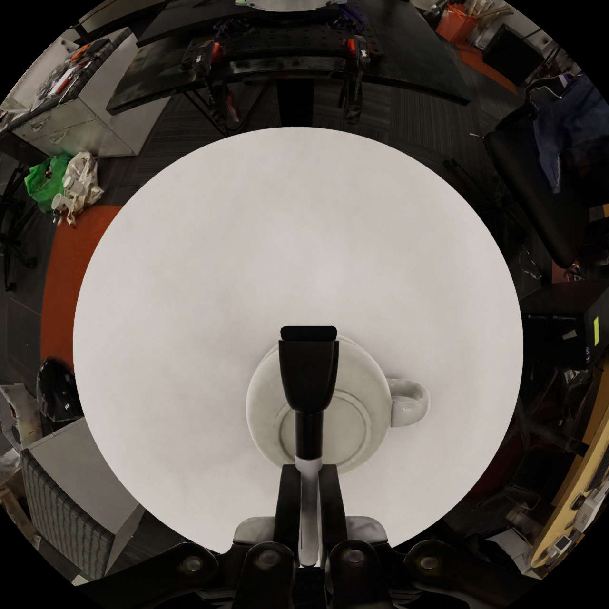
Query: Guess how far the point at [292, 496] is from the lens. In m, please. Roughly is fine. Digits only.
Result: 0.06
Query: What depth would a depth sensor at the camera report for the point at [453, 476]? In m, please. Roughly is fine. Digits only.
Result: 0.23
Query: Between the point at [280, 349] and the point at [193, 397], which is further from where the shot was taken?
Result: point at [193, 397]
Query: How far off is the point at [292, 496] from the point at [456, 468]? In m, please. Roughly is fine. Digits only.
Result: 0.31
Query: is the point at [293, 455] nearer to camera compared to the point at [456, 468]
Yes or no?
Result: yes
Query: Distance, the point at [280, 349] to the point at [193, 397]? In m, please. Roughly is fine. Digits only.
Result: 0.21
